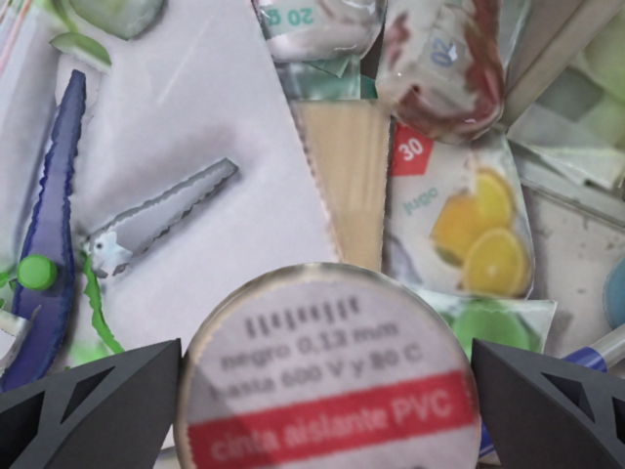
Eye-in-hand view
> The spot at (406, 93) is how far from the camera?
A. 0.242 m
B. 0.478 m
A.
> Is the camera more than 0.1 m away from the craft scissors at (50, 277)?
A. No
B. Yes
B.
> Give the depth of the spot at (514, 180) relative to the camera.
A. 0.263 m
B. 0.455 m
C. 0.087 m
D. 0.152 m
A.
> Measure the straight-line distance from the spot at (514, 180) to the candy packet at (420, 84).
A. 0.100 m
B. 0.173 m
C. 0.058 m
C.
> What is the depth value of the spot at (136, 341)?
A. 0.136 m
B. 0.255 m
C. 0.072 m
B.
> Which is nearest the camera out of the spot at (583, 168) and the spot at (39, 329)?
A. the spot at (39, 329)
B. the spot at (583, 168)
A.
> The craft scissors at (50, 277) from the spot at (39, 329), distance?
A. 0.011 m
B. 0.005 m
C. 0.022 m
C.
